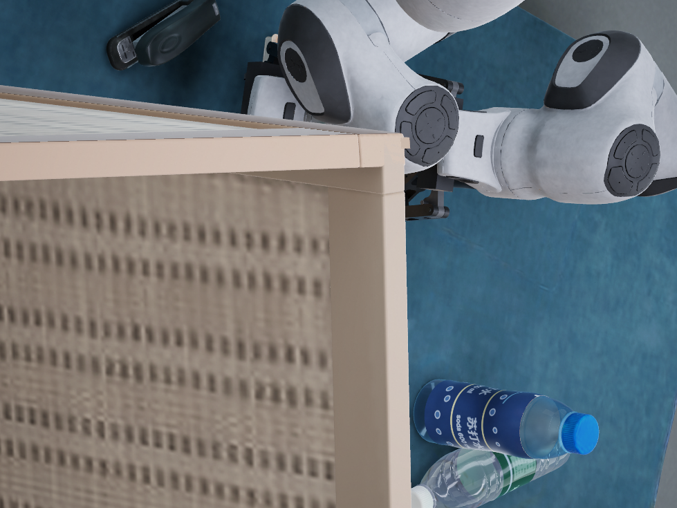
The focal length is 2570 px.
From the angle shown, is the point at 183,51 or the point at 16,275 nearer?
the point at 16,275

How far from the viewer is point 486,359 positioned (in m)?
2.783

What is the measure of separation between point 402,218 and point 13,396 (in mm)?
300

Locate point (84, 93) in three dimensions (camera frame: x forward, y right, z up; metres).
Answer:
(2.343, -0.232, 0.146)

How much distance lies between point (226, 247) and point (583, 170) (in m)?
1.188

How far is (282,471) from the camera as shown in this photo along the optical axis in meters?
1.222

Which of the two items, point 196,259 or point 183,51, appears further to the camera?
point 183,51

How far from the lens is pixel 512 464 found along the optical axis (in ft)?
8.948

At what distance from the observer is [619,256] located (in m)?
2.939

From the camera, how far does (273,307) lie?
3.979 ft

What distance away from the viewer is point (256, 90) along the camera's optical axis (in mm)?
2295

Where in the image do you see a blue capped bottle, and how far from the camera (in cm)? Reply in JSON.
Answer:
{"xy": [492, 426], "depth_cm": 262.2}

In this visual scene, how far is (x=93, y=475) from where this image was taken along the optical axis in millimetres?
1321

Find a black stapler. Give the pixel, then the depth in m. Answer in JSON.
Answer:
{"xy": [129, 43], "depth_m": 2.367}

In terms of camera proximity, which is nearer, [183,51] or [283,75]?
[283,75]

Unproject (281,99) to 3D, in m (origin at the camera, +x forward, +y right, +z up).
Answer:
(2.295, -0.051, 0.138)

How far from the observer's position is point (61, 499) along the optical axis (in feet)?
4.399

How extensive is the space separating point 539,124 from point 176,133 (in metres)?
1.376

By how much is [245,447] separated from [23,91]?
22.0 centimetres
